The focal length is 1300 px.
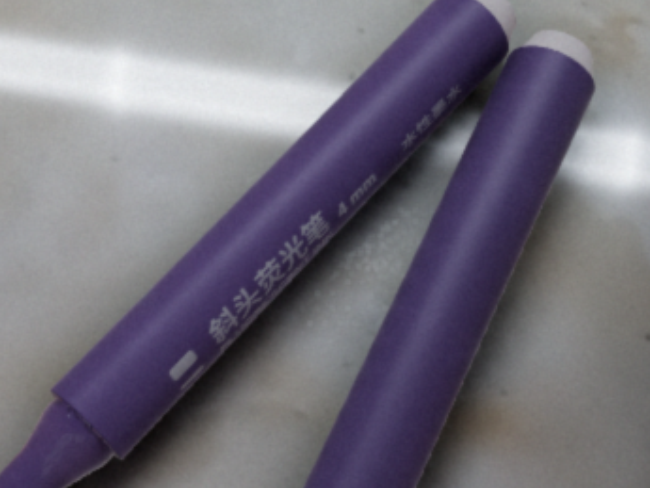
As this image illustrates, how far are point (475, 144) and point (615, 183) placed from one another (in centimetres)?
2.9

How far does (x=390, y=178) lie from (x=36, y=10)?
0.232 ft

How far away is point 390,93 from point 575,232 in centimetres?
4.0

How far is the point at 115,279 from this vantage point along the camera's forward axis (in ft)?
0.695

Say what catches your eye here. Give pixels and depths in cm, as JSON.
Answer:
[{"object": "purple pen", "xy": [379, 447], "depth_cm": 18.6}]

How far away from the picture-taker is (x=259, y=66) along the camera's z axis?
0.227m

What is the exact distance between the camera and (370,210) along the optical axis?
21.7 cm

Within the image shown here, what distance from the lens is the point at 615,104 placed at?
0.741 ft

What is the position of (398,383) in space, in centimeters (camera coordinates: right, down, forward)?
(1.1, 2.0, 19.0)

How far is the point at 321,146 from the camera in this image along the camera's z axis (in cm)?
20.3

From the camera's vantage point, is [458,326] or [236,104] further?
[236,104]

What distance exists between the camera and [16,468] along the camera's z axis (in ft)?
0.616

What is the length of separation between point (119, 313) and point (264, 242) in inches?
1.15

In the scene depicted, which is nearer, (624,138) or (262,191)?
(262,191)

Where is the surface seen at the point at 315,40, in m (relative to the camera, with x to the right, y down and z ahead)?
(-0.002, -0.036, 0.229)

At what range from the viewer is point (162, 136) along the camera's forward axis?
8.72 inches

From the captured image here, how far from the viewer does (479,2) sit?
0.213 meters
